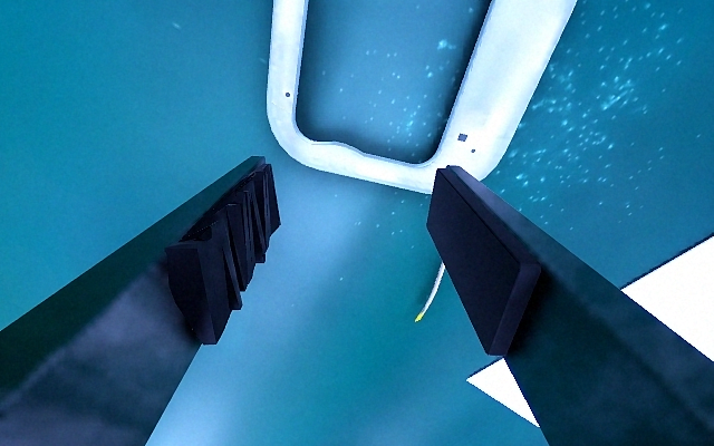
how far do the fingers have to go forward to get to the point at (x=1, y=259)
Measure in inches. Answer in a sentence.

Ignoring sideways offset, the point at (x=1, y=259) is ahead of the fingertips along the gripper's pointing direction by 1.9in.

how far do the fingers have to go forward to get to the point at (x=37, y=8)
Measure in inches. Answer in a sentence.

Ignoring sideways offset, the point at (x=37, y=8) is ahead of the fingertips along the gripper's pointing direction by 1.7in.

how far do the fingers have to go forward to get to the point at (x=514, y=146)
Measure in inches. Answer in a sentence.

Ignoring sideways offset, the point at (x=514, y=146) is ahead of the fingertips along the gripper's pointing direction by 1.6in.

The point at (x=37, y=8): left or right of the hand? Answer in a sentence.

To grasp the point at (x=37, y=8), the jaws have to slide left.

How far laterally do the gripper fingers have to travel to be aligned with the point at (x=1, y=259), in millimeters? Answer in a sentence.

The left/right displacement of the point at (x=1, y=259) relative to the tool tip is 183mm left.

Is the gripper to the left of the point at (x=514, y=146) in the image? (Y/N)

Y

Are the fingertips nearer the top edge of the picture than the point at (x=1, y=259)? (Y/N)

Y.

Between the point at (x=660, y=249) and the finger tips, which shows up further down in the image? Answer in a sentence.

In the image, the point at (x=660, y=249) appears further down.

